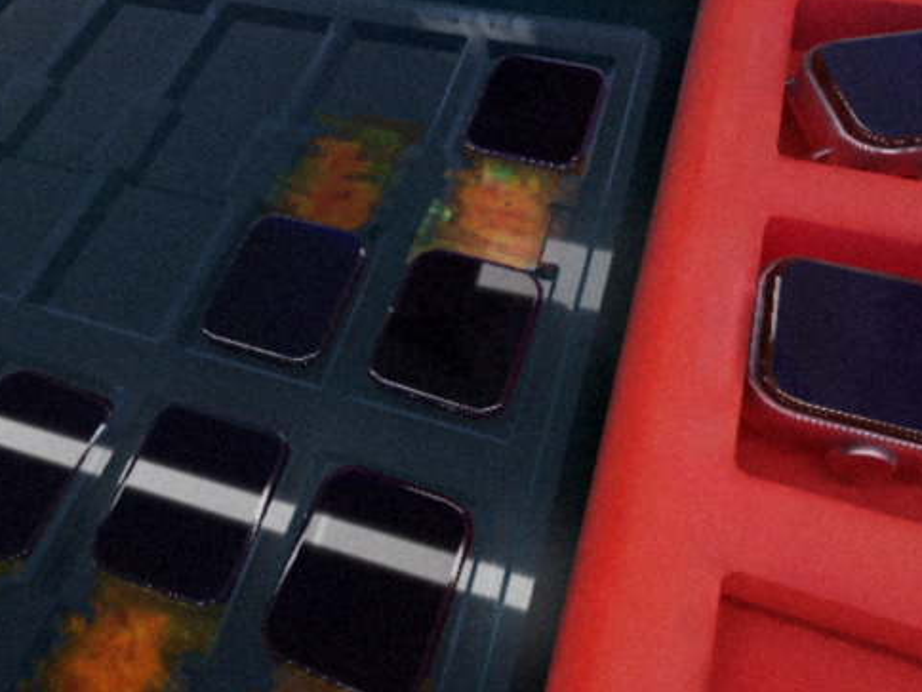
Can you tell whether the screen at (347, 631) is broader than 20 millimetres? Yes or no?
Answer:
Yes.
How far does the plastic screen tray at (61, 244) lie from the point of view of this shot in mm?
Answer:
Around 155 millimetres.
Distance from the plastic screen tray at (61, 244) to the screen at (347, 631) in mm?
Answer:
Around 121 millimetres.
